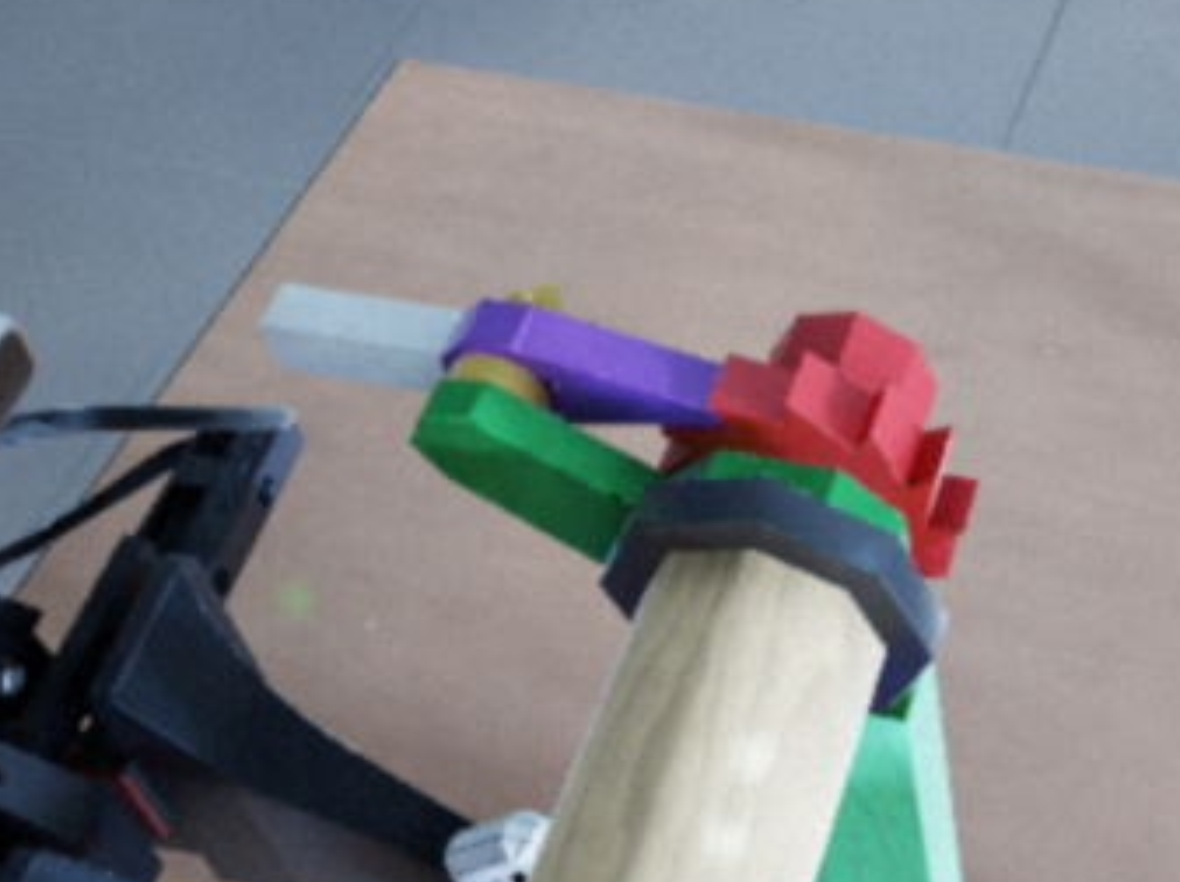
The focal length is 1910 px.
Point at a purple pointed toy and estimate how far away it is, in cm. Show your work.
Position in the image: (607, 386)
Edge pixels: (266, 309), (710, 393)
Span in pixels = √((710 − 266)² + (393 − 309)²) = 452 px
Actual span ≈ 5.5 cm
Depth = focal length × actual span / span in pixels = 1910 × 5.5 / 452 = 23.2 cm
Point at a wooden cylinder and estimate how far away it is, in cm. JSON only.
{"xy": [747, 705], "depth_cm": 19.1}
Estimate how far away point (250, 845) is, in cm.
30.7
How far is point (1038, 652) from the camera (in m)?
0.41
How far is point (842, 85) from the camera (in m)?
1.70
